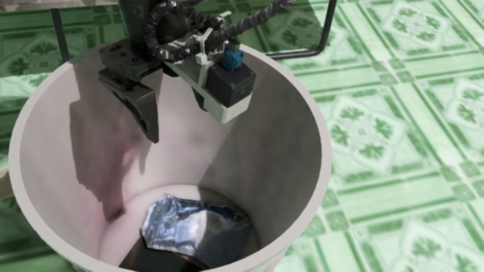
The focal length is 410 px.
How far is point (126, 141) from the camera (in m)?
0.599
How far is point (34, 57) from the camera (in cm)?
89.4
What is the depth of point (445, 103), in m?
0.919
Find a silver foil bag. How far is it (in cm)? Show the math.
Position in the image: (166, 228)
Edge pixels: (147, 212), (245, 244)
Size in the image = √((245 − 147)² + (244 − 212)²) = 103 px
Physical size ≈ 16.8 cm
Depth = focal length × physical size / size in the image = 410 × 16.8 / 103 = 66.9 cm
